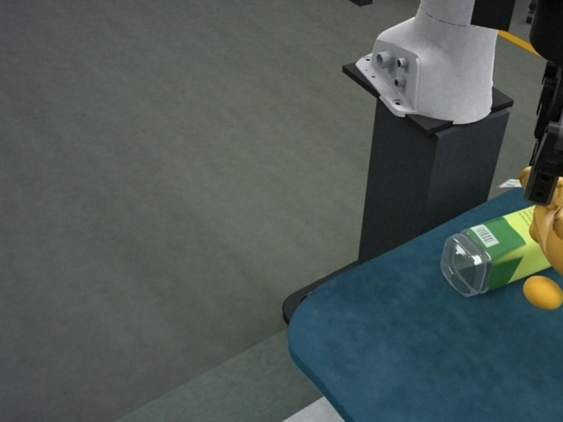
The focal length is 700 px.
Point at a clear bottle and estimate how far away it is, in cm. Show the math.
Location: (479, 248)
Endpoints: (483, 223), (504, 284)
Size in the image = sqrt((504 - 483)**2 + (284 - 223)**2) = 65 px
Real size ~ 6.8 cm
Depth = focal length * real size / size in the image = 700 * 6.8 / 65 = 73.2 cm
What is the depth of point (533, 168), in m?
0.511
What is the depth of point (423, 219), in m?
1.055
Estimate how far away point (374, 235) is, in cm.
118.6
